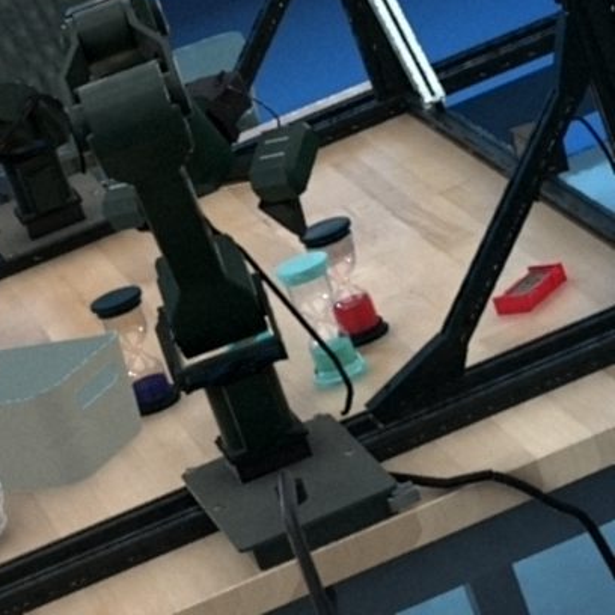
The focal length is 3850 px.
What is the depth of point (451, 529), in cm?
281.1
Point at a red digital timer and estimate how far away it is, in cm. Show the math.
Position in the image: (538, 288)
Edge pixels: (498, 316), (561, 262)
Size in pixels = √((561 - 498)² + (316 - 262)²) = 83 px
Actual size ≈ 7.2 cm
Depth = focal length · actual size / size in pixels = 3850 · 7.2 / 83 = 334.0 cm
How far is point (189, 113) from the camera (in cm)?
270.7
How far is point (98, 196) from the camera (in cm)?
386.6
